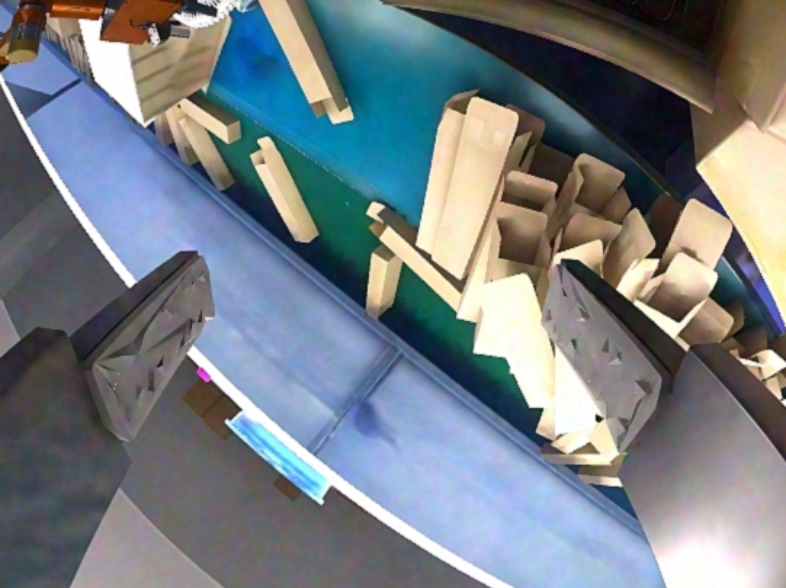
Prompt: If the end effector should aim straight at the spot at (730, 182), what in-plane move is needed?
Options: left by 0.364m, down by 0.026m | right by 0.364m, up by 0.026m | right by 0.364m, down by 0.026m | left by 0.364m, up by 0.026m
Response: right by 0.364m, up by 0.026m

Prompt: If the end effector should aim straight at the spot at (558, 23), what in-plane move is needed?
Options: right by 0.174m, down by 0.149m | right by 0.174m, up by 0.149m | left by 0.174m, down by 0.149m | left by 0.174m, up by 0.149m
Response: right by 0.174m, up by 0.149m

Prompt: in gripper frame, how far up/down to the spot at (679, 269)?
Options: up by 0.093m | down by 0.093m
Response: down by 0.093m

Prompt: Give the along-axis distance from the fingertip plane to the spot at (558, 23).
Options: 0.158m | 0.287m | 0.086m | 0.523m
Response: 0.287m

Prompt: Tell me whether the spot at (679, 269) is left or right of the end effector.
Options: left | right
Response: right

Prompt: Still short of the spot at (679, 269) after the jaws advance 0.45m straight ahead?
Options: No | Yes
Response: No

